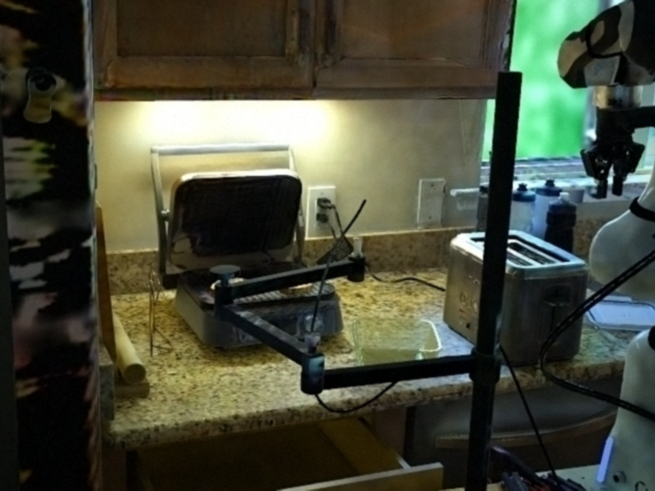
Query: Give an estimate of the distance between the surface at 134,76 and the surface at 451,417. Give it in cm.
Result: 85 cm
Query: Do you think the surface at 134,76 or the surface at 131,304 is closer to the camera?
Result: the surface at 134,76
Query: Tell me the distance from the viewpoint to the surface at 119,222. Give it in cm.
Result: 204 cm
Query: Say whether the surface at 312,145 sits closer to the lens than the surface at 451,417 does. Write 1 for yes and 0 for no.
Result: 0
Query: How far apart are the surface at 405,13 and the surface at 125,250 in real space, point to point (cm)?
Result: 79 cm
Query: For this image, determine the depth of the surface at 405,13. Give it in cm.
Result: 182 cm
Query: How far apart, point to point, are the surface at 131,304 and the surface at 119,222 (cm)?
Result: 18 cm
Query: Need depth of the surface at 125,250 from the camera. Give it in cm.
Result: 206 cm
